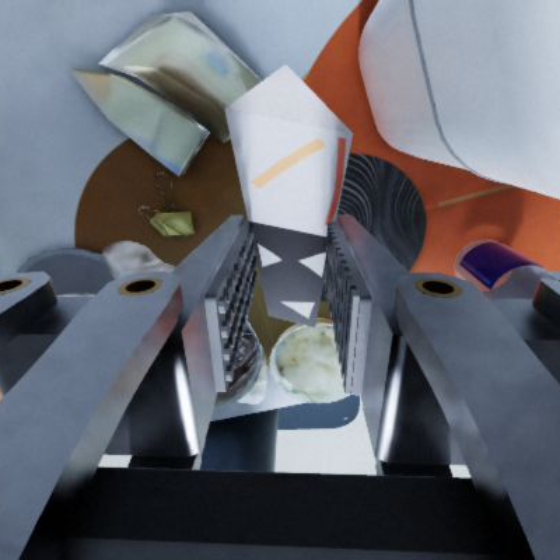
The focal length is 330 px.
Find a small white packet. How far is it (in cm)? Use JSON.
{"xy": [300, 202], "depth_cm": 9.7}
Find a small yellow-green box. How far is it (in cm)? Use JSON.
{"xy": [179, 220], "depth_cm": 34.4}
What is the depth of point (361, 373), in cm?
6.1
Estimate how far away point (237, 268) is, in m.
0.073
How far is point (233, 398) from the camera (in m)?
0.395
